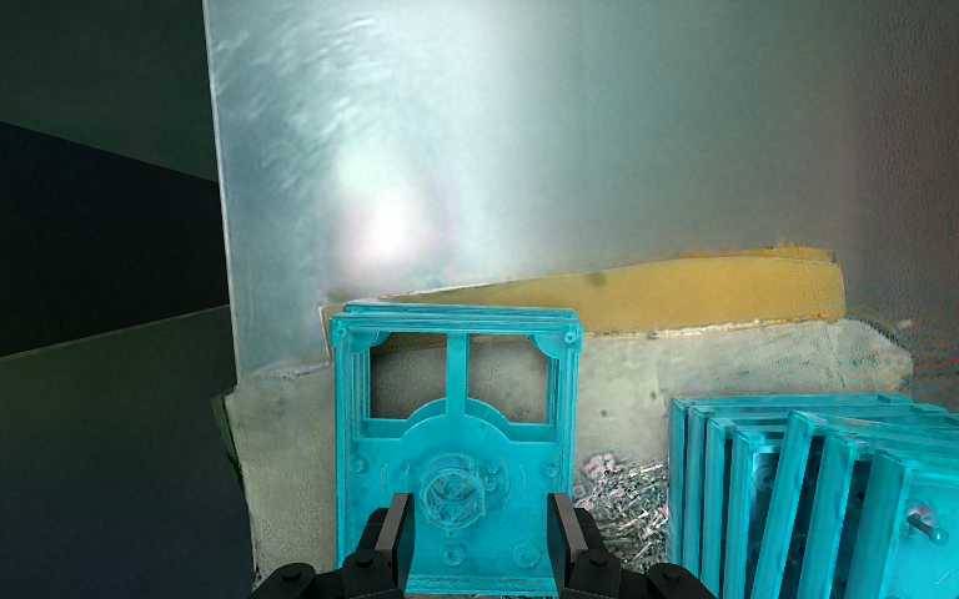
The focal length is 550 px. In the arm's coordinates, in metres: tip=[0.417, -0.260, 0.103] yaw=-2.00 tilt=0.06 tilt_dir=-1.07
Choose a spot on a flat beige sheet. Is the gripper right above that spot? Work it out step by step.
Flat beige sheet: at (606, 422)
Going straight down, the gripper lands at: (478, 496)
Error right in the image ≈ 0.064 m
Error up in the image ≈ 0.013 m
Image right, in the arm's axes = (cos(yaw), sin(yaw)) = (cos(-2.00), sin(-2.00)) = (-0.416, -0.909)
Image up, in the arm's axes = (-sin(yaw), cos(yaw)) = (0.909, -0.416)
Move = error right × image right + error up × image up = 0.064 × (-0.416, -0.909) + 0.013 × (0.909, -0.416) = (-0.015, -0.064) m
Target = tip + move = (0.417, -0.260) + (-0.015, -0.064) = (0.402, -0.324) m
Distance to move = √((-0.015)² + (-0.064)²) = 0.066 m
Lined up (within 0.02 m)? 0.066 ≥ 0.02, so no
